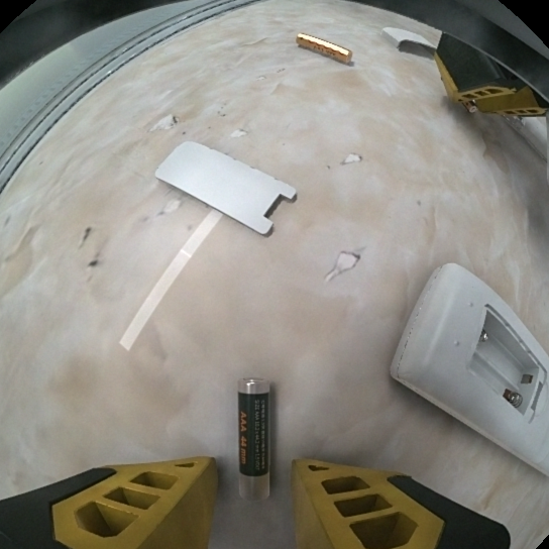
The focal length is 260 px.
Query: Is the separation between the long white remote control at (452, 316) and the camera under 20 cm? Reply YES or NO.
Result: YES
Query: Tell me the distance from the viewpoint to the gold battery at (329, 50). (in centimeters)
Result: around 13.0 cm
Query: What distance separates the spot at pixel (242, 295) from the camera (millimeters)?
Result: around 88 mm
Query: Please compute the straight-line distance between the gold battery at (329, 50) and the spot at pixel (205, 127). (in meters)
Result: around 0.114 m
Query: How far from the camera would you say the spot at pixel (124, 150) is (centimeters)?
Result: around 10.7 cm
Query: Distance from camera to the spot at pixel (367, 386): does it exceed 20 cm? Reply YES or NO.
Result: NO
